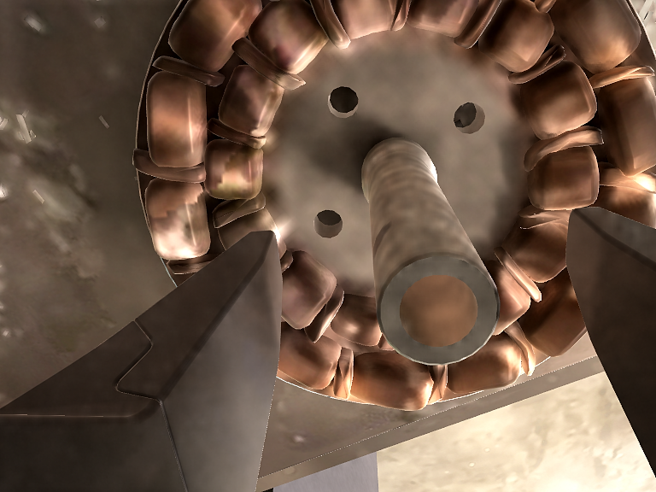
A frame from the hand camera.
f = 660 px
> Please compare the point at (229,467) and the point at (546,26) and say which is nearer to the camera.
The point at (229,467)
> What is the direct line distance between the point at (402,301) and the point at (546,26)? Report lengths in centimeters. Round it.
9 centimetres
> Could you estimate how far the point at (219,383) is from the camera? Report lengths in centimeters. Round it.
8 centimetres
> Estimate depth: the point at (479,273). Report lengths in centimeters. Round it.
8 centimetres
